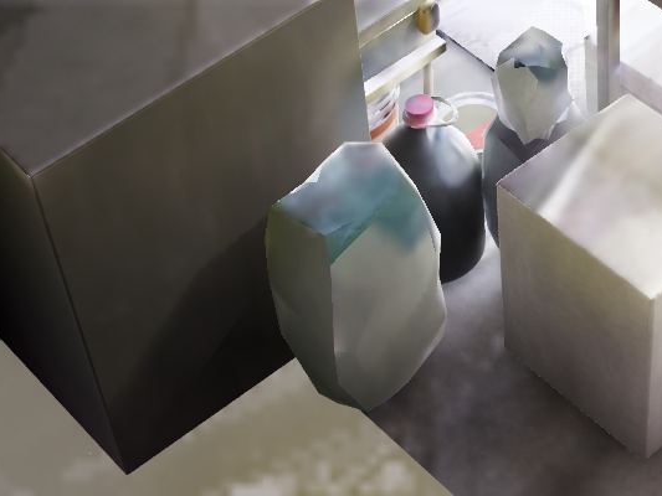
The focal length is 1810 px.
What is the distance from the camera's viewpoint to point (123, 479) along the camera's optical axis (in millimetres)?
3958

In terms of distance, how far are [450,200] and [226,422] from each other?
0.700 metres

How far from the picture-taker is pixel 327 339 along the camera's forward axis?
370.1 cm

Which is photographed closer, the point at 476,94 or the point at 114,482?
the point at 114,482

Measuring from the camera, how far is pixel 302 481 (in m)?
3.907

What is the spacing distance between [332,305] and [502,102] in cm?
61.5

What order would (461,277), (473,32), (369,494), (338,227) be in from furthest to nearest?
(473,32) > (461,277) > (369,494) > (338,227)

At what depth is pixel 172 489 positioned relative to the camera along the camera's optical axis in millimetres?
3928

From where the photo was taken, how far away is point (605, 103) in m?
3.968

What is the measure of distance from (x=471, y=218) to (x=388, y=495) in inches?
25.88

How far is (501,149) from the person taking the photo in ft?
12.971

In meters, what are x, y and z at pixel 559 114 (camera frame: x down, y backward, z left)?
(-0.285, -3.862, -0.487)

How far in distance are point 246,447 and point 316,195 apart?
0.675m

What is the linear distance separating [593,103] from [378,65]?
1.734ft

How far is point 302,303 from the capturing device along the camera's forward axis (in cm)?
367.0

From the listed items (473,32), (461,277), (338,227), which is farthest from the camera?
(473,32)

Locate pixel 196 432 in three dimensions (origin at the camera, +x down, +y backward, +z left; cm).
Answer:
(40.9, -402.2, 29.8)

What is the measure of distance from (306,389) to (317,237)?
0.625 metres

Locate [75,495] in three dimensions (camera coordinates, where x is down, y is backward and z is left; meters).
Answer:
(0.539, -3.943, 0.557)

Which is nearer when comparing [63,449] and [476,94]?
[63,449]

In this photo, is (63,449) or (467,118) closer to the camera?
(63,449)

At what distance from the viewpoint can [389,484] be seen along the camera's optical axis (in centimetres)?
388.0

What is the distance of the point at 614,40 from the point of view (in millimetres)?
3832
